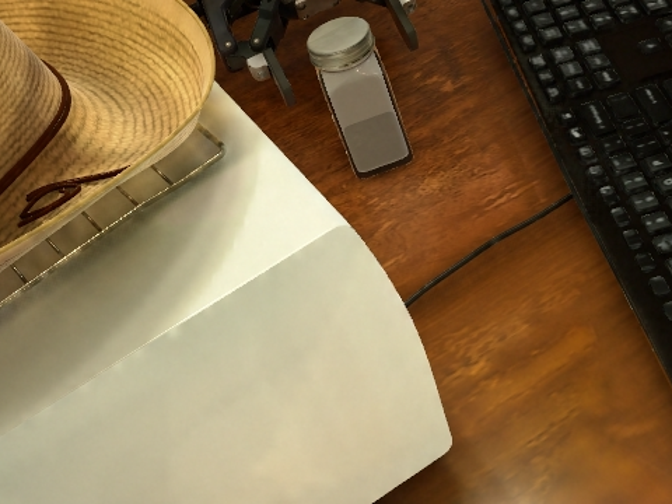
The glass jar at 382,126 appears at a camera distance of 0.817 metres.
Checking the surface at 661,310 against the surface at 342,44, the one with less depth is the surface at 661,310.
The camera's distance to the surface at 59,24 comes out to 0.659 metres.
